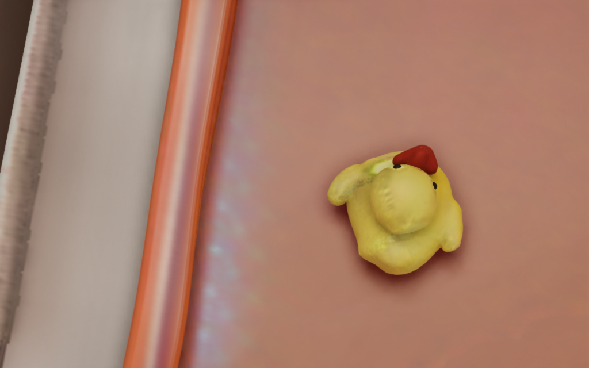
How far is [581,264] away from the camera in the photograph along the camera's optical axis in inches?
15.71

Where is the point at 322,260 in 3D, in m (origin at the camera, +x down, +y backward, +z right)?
(0.020, -0.403, 0.007)

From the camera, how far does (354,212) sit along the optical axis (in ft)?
1.283

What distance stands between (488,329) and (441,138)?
0.052m

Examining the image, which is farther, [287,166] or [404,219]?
[287,166]

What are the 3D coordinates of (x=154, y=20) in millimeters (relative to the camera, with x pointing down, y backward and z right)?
(-45, -421, -39)

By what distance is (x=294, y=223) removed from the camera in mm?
404

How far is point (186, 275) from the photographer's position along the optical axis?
1.281 feet

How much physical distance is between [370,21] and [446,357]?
0.092 metres

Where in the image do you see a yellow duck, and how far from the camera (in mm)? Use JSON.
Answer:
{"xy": [415, 203], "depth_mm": 372}

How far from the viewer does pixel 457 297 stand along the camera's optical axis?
0.400 m

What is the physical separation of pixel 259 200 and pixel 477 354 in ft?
0.230

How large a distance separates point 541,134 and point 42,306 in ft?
0.463

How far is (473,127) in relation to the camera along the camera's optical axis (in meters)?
0.406

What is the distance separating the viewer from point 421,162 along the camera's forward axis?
378 millimetres

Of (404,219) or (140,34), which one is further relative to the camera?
(140,34)

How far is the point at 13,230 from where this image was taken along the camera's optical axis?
41.5 centimetres

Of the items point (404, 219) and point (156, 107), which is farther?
point (156, 107)
